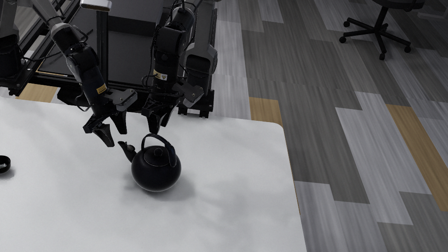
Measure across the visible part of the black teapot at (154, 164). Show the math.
Actual size ≈ 14.9 cm
Edges: (143, 138), (165, 189)
Size in the image = √((165 - 143)² + (189 - 138)²) = 56 px
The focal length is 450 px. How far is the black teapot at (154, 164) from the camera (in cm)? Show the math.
Depth = focal length × actual size / size in the image = 450 × 14.9 / 56 = 119.7 cm
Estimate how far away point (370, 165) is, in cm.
266.3
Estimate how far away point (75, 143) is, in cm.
132.3
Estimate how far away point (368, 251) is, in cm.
214.9
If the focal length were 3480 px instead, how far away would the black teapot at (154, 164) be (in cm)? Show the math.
Depth = focal length × actual size / size in the image = 3480 × 14.9 / 56 = 925.9 cm
